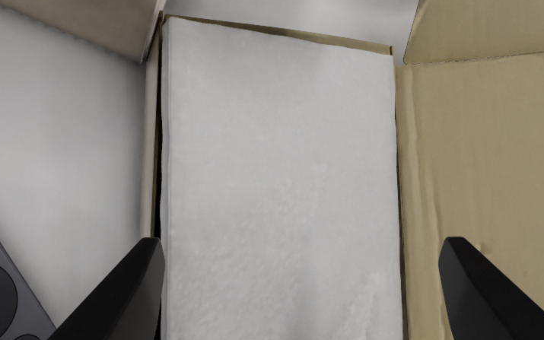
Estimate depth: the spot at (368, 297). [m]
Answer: ~0.217 meters
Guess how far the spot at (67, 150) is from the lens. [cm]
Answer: ~22.9 centimeters
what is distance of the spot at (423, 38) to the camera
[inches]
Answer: ~9.7 inches
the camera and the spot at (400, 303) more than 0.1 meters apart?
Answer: yes
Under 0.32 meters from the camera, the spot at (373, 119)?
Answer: yes
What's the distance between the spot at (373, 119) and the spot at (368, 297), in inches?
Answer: ~3.3 inches
